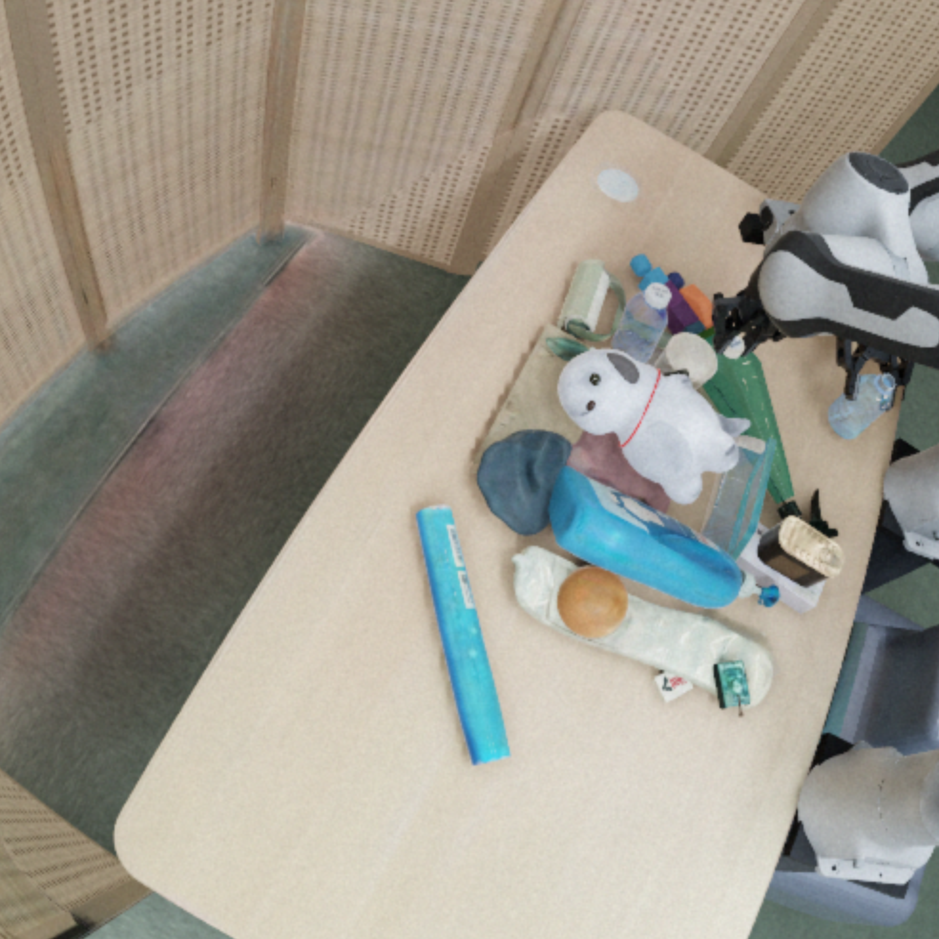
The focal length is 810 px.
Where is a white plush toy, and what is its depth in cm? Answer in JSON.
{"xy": [619, 401], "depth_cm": 93.7}
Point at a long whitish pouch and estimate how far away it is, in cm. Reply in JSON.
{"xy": [661, 638], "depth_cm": 92.5}
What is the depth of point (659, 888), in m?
0.808
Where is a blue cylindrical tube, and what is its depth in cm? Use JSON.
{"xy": [438, 554], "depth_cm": 87.3}
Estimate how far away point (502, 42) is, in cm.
140.6
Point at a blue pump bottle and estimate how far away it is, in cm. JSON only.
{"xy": [647, 544], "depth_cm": 87.9}
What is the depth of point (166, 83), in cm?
124.0
